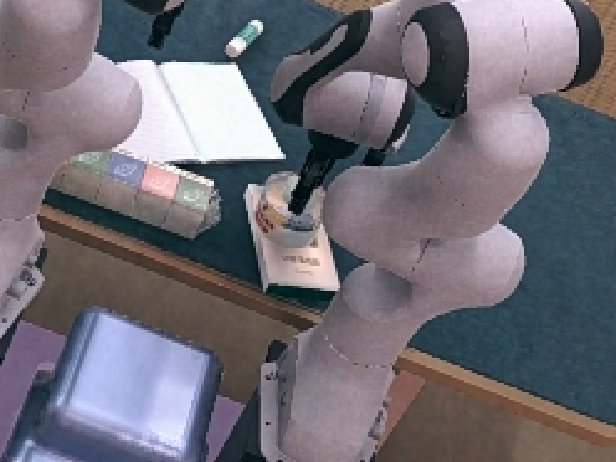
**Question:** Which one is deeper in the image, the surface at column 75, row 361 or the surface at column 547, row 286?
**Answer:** the surface at column 547, row 286

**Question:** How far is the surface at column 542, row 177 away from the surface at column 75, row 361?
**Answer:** 0.99 meters

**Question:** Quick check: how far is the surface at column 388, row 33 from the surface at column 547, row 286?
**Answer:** 0.80 meters

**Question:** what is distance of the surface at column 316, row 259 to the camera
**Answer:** 2.35 meters

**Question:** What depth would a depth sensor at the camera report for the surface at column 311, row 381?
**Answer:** 2.08 meters

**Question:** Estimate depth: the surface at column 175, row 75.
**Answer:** 2.53 meters

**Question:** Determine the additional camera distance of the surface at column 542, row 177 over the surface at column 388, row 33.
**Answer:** 0.86 meters

